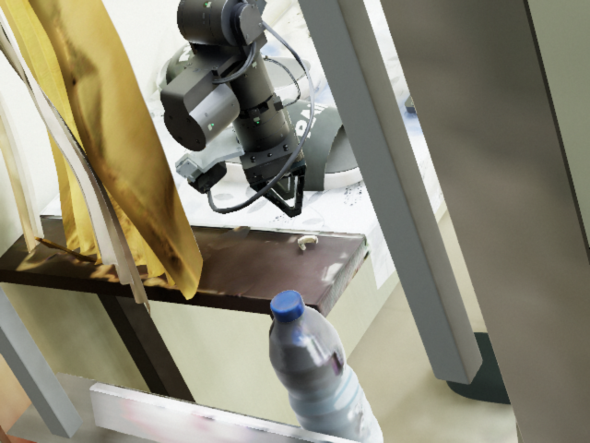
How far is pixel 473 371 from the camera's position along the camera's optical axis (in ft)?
3.534

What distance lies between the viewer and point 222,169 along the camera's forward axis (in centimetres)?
140.7

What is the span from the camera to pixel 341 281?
1.433 meters

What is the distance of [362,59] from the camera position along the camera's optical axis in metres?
0.892

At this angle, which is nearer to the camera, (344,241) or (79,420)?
(344,241)

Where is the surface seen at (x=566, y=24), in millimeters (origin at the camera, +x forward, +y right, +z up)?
(795, 171, 124)

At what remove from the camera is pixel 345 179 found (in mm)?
1533

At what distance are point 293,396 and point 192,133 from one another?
1.049 feet

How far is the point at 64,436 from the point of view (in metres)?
1.581

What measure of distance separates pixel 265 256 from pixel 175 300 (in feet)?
0.405

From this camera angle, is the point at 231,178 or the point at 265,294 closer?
the point at 265,294

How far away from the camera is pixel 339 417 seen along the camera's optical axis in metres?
1.402

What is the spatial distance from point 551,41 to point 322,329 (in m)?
0.609

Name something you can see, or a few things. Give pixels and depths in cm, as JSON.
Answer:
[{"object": "clear water bottle", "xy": [315, 394], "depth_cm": 137.8}]

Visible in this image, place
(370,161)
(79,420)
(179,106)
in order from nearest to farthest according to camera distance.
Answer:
(370,161) < (179,106) < (79,420)

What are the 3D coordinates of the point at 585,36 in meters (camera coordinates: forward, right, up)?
(0.794, 0.183, 0.117)

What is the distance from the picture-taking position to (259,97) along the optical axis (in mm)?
1344

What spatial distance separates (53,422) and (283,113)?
0.502 meters
